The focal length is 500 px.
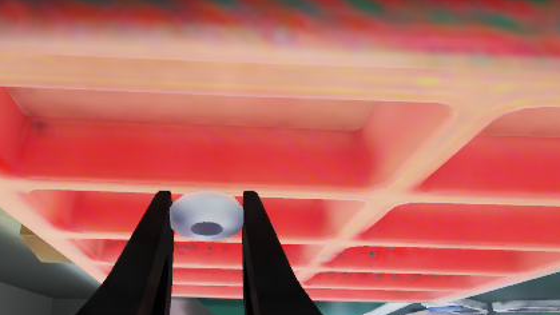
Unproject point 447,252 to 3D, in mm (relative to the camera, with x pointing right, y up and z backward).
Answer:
(118, -68, -376)

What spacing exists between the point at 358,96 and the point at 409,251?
0.27 meters

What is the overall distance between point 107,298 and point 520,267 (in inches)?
14.22

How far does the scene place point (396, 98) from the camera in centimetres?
13.2

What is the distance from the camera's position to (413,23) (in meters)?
0.12

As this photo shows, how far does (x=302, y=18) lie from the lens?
11.9 cm

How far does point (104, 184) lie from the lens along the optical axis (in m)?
0.19

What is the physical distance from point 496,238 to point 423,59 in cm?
20.5

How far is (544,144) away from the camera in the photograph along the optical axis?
21.7cm

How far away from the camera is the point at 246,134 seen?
0.20 meters

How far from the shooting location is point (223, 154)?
19.5cm

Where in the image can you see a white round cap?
(219, 216)

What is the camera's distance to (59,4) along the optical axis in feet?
0.36

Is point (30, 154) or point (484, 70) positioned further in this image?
point (30, 154)

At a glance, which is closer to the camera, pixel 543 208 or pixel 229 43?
pixel 229 43

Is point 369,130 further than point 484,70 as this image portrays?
Yes

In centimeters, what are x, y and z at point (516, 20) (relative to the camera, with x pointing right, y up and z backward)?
(5.6, 3.3, -12.6)

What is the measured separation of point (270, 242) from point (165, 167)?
0.327ft
